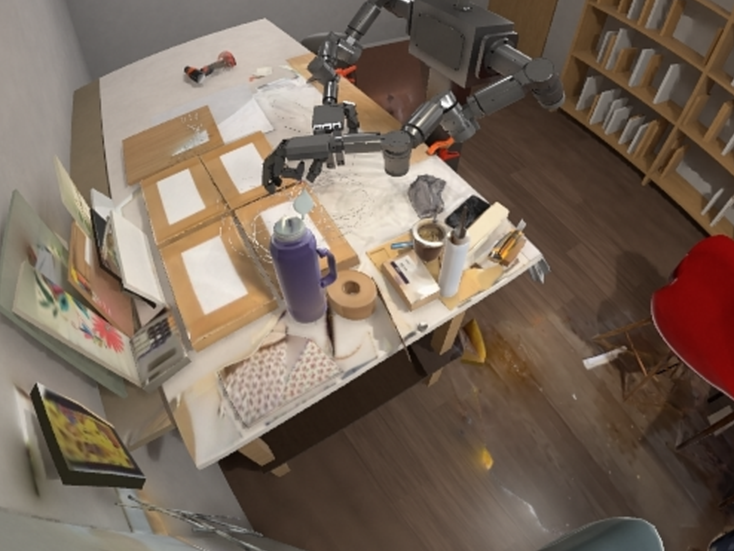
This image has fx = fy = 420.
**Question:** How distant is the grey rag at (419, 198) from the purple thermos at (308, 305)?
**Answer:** approx. 1.7 feet

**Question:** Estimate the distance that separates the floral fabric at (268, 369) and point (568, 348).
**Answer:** approx. 5.6 feet

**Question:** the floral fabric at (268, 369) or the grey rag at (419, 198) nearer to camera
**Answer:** the floral fabric

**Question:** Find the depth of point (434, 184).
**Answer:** approx. 4.2 feet

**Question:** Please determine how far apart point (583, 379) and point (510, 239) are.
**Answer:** approx. 4.1 feet

